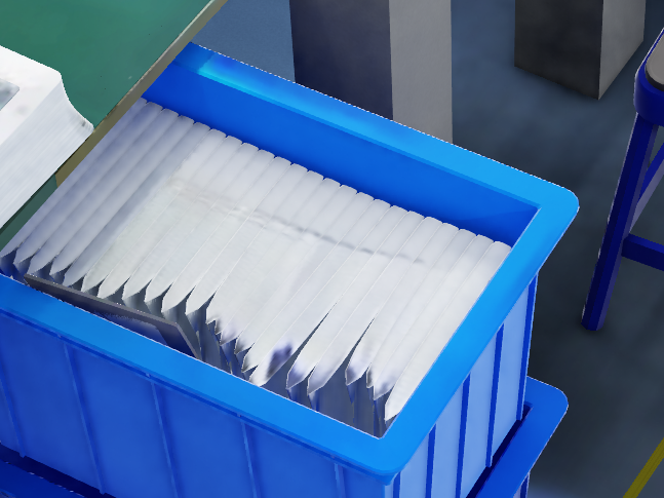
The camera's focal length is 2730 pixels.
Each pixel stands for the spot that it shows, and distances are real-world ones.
How distant is the spot at [158, 326] from the spot at [608, 260]? Tell me briefly. Roughly 0.92 meters.
Straight-line distance, the spot at [484, 453] to the spot at [358, 125]? Tell me briefly. Best guess: 0.41 meters.
What depth does the camera see the spot at [556, 65] at? Tell me briefly. Looks like 3.94 meters.
Give me the range from the camera to the spot at [594, 181]. Tell me briefly. I'd estimate 3.85 meters.
How far off is the spot at [556, 65] from the spot at [652, 190]? Tell me briefly. ~0.38 meters
Is it more than 9 meters from the camera to the spot at [608, 260]? Reply YES or NO. NO
What depth would a depth sensor at the camera report for the spot at [484, 453]? Tell me briefly. 3.09 meters, roughly.
